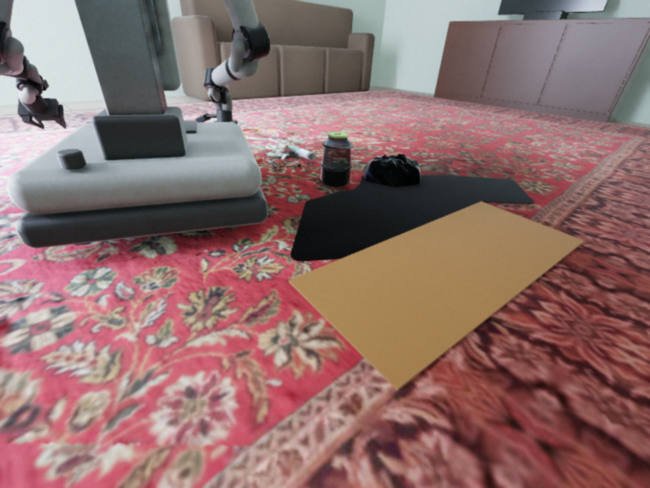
I want to know how far the surface at (x=134, y=136) is from the camera. Tell me briefly.
Answer: Looks like 63.9 centimetres.
depth of the black sheet at (x=371, y=205)
Tell me briefly.
Answer: Somewhere near 98.6 centimetres.
Check the photo: how much farther is the black plastic bag at (x=389, y=166) than the surface at (x=114, y=135)? Tell me briefly.
Answer: 49.8 centimetres behind.
